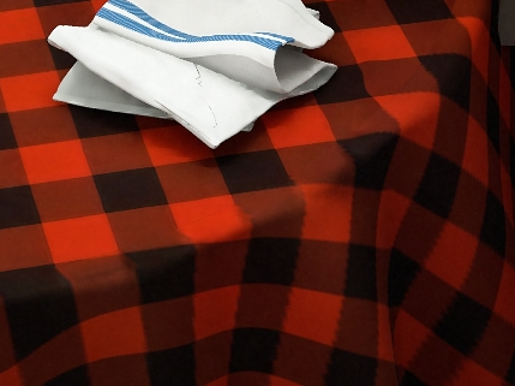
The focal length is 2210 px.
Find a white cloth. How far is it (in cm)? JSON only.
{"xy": [143, 71], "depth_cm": 142.6}
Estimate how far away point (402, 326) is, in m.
1.529
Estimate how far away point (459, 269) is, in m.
1.520
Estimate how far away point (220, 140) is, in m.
1.401
